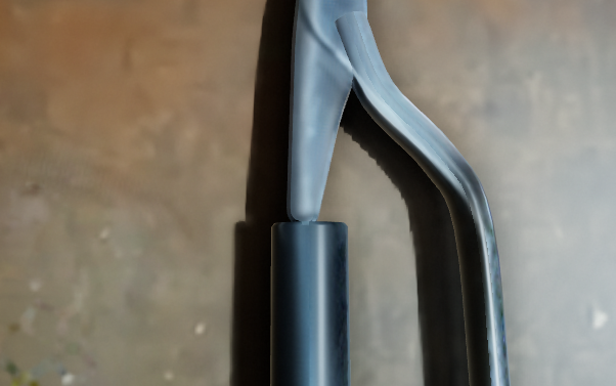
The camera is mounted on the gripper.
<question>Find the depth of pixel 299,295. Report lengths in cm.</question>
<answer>10.8 cm</answer>
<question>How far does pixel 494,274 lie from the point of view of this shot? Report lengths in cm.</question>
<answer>11.0 cm</answer>
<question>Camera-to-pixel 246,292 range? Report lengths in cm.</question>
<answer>12.3 cm</answer>
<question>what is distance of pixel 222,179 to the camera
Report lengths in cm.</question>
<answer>12.4 cm</answer>
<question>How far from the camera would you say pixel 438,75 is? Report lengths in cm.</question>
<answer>12.5 cm</answer>
